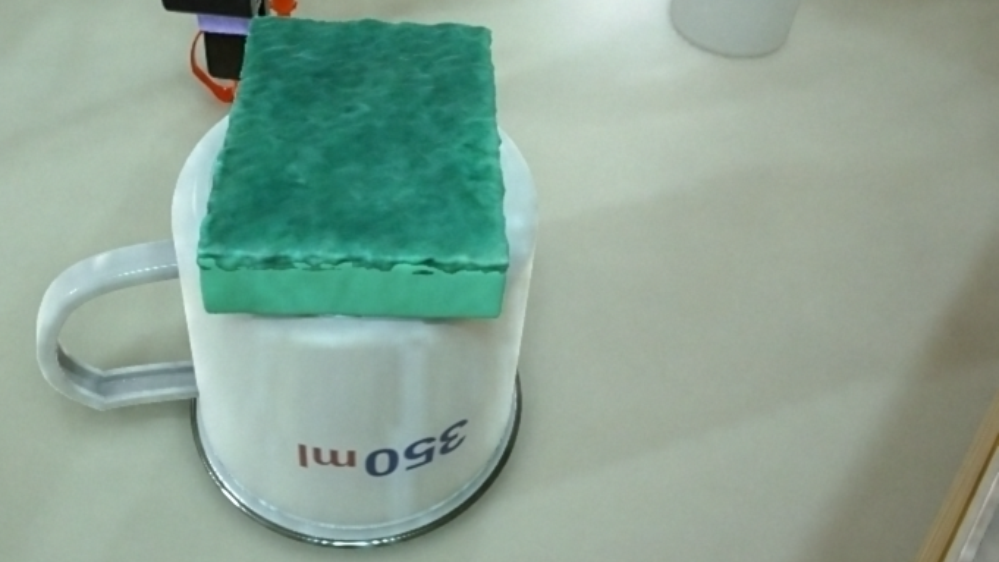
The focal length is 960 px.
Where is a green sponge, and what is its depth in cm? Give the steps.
Location: (317, 176)
Edge pixels: (214, 164), (501, 169)
Apparent size = √((501 − 214)² + (169 − 164)²) = 287 px
Real size ≈ 6.0 cm
Distance from the camera = focal length × real size ÷ apparent size = 960 × 6.0 ÷ 287 = 20.1 cm
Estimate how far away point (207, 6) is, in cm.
28.5
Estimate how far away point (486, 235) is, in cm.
19.1
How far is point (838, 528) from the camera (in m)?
0.263
